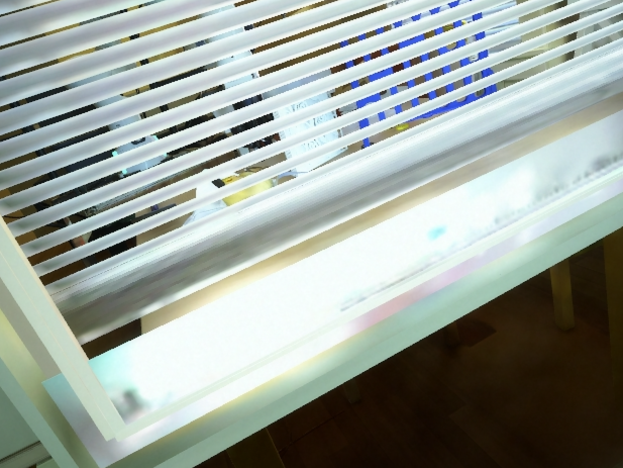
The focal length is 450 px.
please estimate depth for the point at [538, 323]
(in m)
1.411

quick check: the point at [213, 205] or the point at [522, 405] closer to cam?
point at [213, 205]

How far from the camera would you say the point at [529, 294] is? (in m)
1.553

Determine the distance from the point at [522, 405] to the point at [340, 153]. (in m)
0.800

Roughly how far is the point at [529, 294] from the point at [466, 346] in the actual scene? (in m)
0.328

